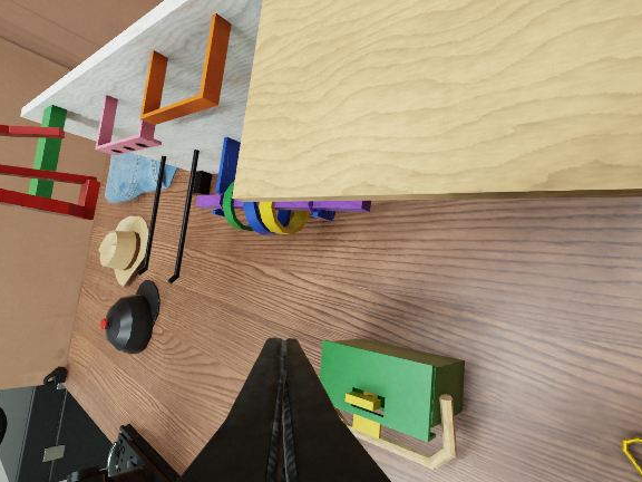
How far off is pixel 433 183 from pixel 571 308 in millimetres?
271

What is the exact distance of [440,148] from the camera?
122 millimetres

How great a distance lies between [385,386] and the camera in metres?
0.328

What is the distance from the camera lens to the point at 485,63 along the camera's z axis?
0.118m

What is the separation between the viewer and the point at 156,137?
0.476 metres

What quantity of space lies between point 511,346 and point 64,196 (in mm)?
1013

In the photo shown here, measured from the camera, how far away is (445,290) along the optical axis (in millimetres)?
385

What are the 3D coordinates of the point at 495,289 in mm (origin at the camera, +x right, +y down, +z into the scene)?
(155, 44, 359)

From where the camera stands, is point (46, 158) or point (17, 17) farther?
point (17, 17)

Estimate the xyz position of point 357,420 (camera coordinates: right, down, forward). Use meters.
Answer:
(0.030, 0.158, 0.339)

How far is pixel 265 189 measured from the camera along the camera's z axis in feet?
0.551

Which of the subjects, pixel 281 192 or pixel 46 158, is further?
pixel 46 158

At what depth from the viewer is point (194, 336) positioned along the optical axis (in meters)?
0.620

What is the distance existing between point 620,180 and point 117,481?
0.700 metres

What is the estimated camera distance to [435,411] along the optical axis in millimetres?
310

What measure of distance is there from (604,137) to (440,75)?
0.049 m
